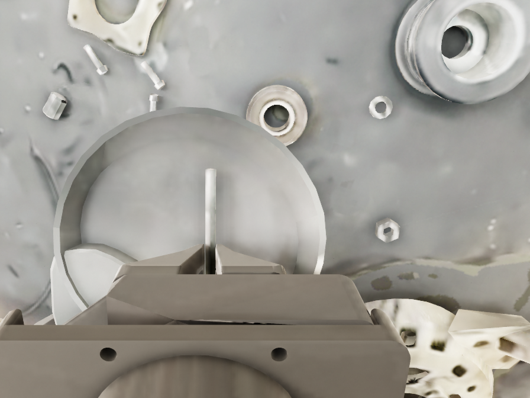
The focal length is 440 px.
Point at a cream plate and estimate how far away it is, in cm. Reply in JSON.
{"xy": [81, 16], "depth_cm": 24.9}
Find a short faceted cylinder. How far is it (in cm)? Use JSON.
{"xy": [51, 106], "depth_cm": 26.1}
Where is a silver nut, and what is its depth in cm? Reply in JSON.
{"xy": [387, 224], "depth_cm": 27.1}
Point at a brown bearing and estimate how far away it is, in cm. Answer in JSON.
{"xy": [272, 92], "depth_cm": 24.8}
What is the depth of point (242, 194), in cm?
21.8
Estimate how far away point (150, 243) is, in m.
0.223
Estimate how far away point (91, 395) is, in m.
0.107
